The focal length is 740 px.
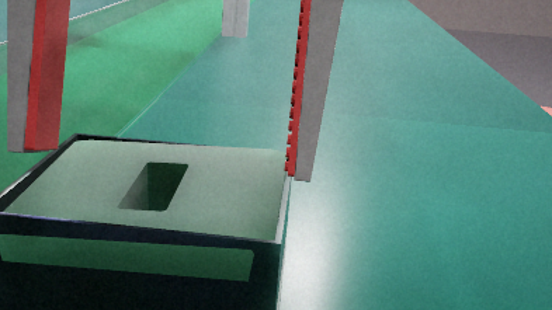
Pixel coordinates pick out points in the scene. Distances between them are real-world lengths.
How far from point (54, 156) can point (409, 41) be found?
1077 mm

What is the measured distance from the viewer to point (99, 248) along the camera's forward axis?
25.1cm

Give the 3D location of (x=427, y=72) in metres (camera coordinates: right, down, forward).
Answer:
(0.209, -0.114, 1.028)

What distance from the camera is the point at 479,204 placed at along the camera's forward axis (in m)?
0.524

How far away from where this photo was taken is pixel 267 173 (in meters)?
0.315

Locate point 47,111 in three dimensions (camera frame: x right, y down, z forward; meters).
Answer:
(-0.069, -0.013, 0.221)

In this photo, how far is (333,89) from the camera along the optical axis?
0.869 meters

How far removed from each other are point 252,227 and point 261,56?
2.634ft

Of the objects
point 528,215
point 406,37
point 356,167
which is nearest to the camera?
point 528,215

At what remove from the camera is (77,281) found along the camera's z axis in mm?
255

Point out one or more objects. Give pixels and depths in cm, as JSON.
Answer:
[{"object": "dark box", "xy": [68, 303], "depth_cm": 25.8}]

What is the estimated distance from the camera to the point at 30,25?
0.692 ft

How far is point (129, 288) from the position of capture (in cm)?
25.5

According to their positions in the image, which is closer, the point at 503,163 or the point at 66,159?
the point at 66,159

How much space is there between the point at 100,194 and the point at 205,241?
0.202ft

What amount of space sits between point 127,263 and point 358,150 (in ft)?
1.305

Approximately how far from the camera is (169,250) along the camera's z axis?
24.9cm
